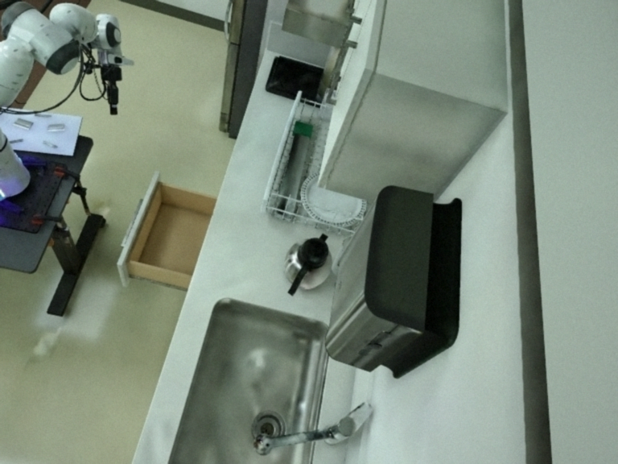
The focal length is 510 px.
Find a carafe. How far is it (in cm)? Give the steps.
Position in the image: (313, 274)
Endpoints: (297, 241), (315, 287)
Size in pixels = sqrt((315 - 297)**2 + (287 - 241)**2) = 49 px
Actual size ~ 17.3 cm
Depth = focal length * actual size / size in pixels = 510 * 17.3 / 49 = 180.1 cm
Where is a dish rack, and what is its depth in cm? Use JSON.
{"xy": [278, 152], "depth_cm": 191.0}
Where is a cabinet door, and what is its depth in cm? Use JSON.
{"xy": [366, 47], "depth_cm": 113.9}
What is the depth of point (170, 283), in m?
2.077
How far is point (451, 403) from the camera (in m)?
1.004
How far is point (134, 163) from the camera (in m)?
2.878
